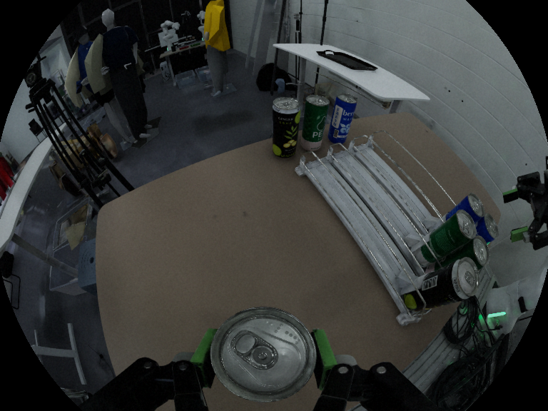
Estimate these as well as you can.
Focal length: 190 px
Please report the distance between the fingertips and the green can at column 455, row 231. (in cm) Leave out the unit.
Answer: 28.8
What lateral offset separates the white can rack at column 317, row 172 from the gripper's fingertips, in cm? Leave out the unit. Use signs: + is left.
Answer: -10.1
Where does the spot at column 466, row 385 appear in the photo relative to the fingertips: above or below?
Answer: below
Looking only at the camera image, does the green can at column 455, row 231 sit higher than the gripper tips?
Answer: yes
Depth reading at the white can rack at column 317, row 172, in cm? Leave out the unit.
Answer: 40.8
